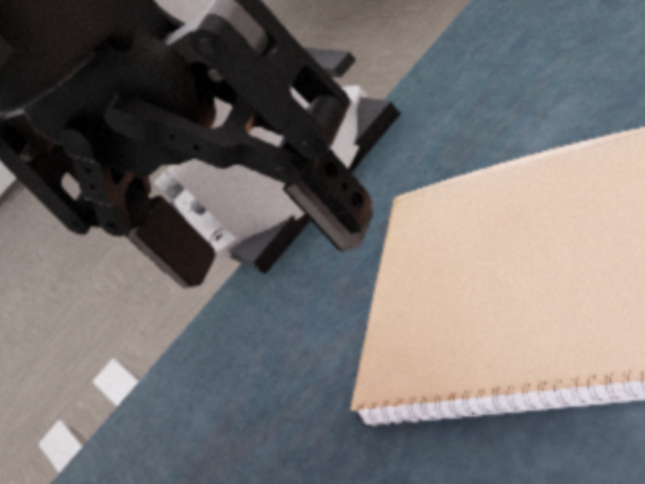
Query: What distance is there between the tan notebook at 570,320 and pixel 231,181?
Result: 33.8 cm
Query: Nearer to camera: pixel 110,137, or the tan notebook at 570,320?
Result: Pixel 110,137
Query: What's the depth to pixel 183,32?
Result: 32.6 cm
Query: What margin of depth does pixel 481,209 have over pixel 628,318?
Result: 10.7 cm
Query: Compared with pixel 231,181, is pixel 550,248 farther from the camera?
Result: No
Query: What's the as-the-crow-flies distance from pixel 110,137 to pixel 550,248?
Result: 26.9 cm
